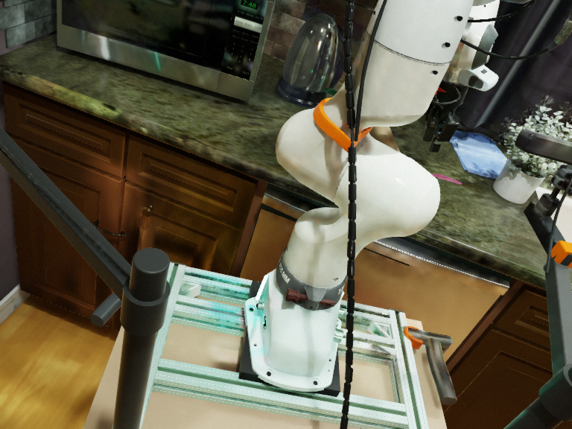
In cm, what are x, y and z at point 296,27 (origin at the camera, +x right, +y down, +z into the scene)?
(3.4, -58.7, 152.2)

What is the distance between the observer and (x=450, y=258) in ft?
3.584

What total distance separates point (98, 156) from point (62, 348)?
76.5 centimetres

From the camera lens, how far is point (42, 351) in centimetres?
157.5

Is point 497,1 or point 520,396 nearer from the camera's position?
point 497,1

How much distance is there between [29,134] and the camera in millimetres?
1208

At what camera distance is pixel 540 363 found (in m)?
1.195

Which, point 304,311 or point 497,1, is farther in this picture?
point 497,1

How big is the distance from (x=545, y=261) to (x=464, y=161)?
38.0 centimetres

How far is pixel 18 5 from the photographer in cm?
114.0

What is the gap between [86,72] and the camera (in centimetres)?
117.7

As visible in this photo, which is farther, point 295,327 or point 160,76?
point 160,76

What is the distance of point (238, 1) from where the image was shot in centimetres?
111.0

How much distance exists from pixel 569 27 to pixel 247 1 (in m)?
0.685

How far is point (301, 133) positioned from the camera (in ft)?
2.231

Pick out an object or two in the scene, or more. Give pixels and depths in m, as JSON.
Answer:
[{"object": "electric kettle", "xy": [322, 66], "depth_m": 1.301}]

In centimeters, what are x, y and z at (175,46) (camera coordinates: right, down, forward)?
(-27.0, -41.0, 118.4)

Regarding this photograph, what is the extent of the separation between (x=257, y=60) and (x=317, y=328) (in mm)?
703
